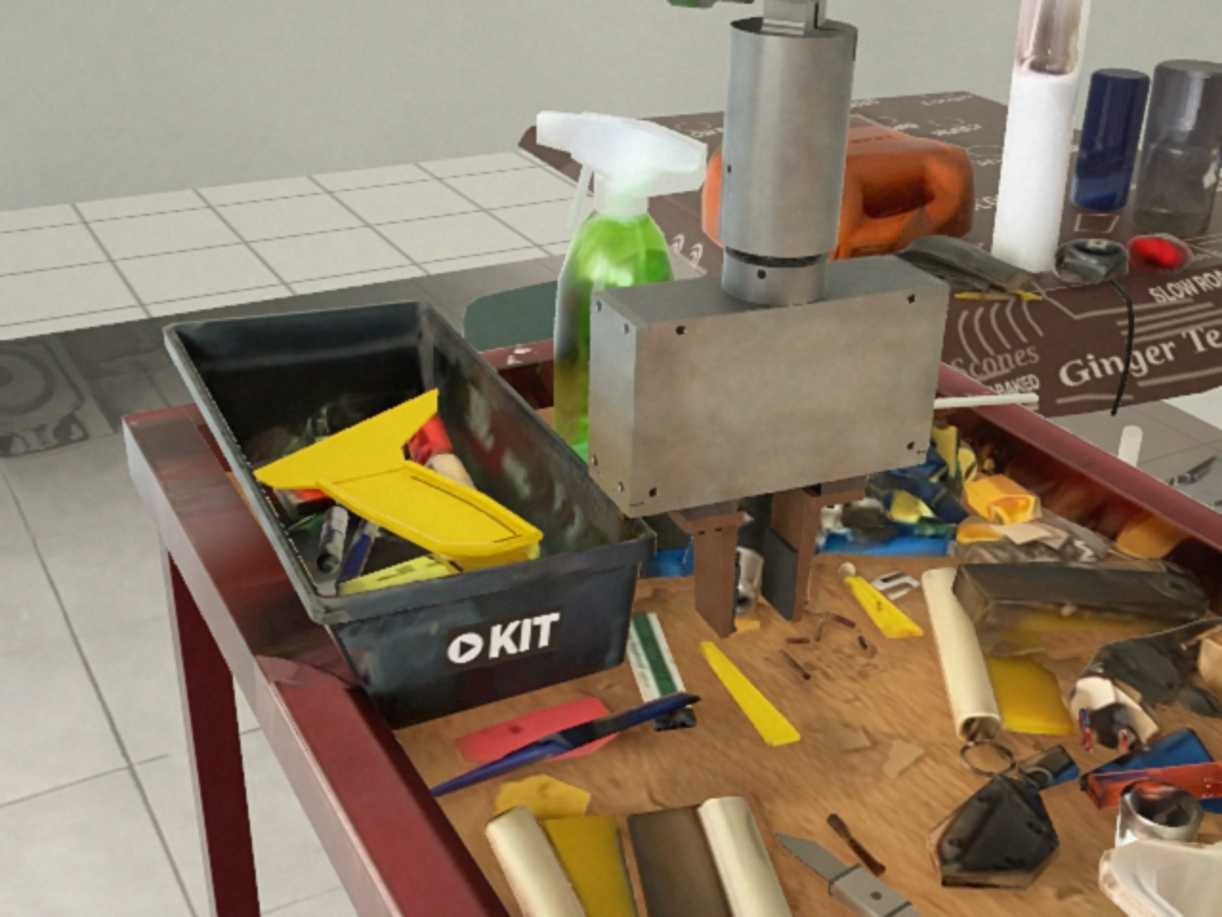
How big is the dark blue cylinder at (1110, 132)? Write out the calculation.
Physical span ≈ 16.0 cm
Edges: (1097, 210), (1122, 69)
Span in the image = sqrt((1122 - 1097)^2 + (210 - 69)^2) = 143 px
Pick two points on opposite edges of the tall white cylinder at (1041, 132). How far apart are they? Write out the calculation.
Physical span ≈ 6.6 cm
Edges: (1006, 128), (1072, 137)
Span in the image = sqrt((1072 - 1006)^2 + (137 - 128)^2) = 67 px
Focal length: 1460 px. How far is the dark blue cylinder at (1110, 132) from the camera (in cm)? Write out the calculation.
Distance = focal length * physical span / span in the image = 1460 * 16.0 / 143 = 163.4 cm
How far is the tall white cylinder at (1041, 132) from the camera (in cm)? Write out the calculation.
Distance = focal length * physical span / span in the image = 1460 * 6.6 / 67 = 143.8 cm
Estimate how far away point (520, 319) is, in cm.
242.2
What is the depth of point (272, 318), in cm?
86.0
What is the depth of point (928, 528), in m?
0.798
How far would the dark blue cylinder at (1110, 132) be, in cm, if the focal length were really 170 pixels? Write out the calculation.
Distance = focal length * physical span / span in the image = 170 * 16.0 / 143 = 19.0 cm
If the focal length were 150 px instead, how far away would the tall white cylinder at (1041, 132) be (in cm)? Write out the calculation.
Distance = focal length * physical span / span in the image = 150 * 6.6 / 67 = 14.8 cm
